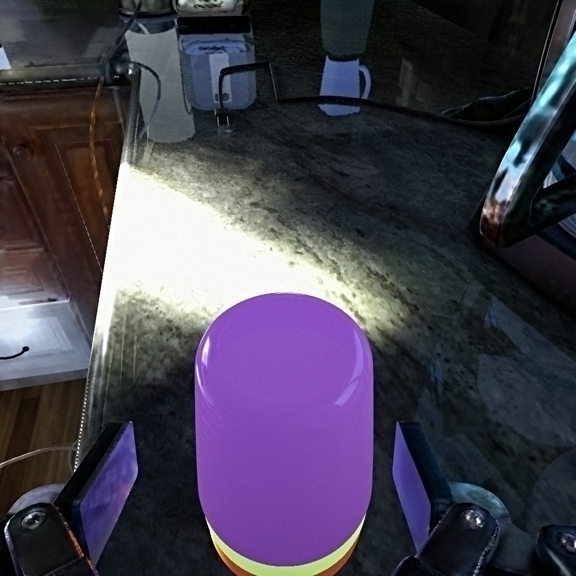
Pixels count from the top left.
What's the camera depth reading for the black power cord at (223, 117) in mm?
Close to 560 mm.

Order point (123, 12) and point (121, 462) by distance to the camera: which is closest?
Point (121, 462) is closer to the camera.

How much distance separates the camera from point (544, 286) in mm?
I'd say 332 mm.

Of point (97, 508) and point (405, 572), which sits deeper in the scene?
Point (97, 508) is more distant.

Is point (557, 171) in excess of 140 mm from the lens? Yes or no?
Yes.

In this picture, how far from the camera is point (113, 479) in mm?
I'd estimate 131 mm.

